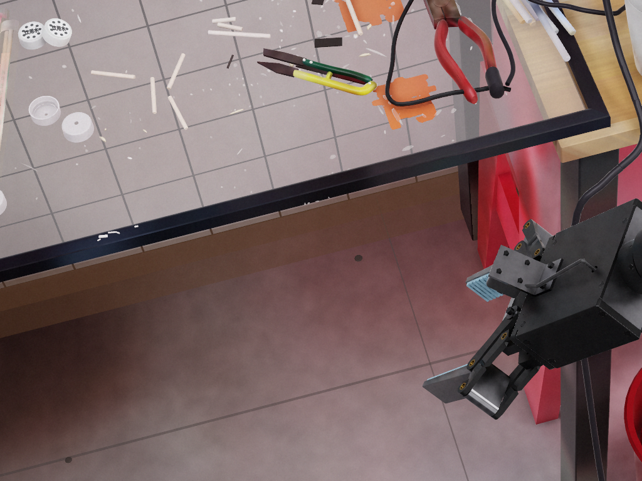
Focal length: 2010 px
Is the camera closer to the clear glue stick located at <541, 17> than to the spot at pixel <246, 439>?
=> yes
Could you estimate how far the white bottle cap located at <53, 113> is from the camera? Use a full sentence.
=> The distance from the camera to the white bottle cap located at <53, 113> is 199 centimetres.
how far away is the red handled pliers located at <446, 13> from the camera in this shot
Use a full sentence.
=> The distance between the lens and the red handled pliers located at <446, 13> is 199 centimetres.
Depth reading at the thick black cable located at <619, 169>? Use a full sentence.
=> The thick black cable located at <619, 169> is at a depth of 189 centimetres.
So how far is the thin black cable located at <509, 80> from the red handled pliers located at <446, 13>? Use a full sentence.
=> The actual distance between the thin black cable located at <509, 80> and the red handled pliers located at <446, 13> is close to 11 centimetres.
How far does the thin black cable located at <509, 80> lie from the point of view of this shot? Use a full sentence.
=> The thin black cable located at <509, 80> has a depth from the camera of 193 centimetres.
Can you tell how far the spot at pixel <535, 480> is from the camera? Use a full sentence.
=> Measured from the camera, the spot at pixel <535, 480> is 259 centimetres away.
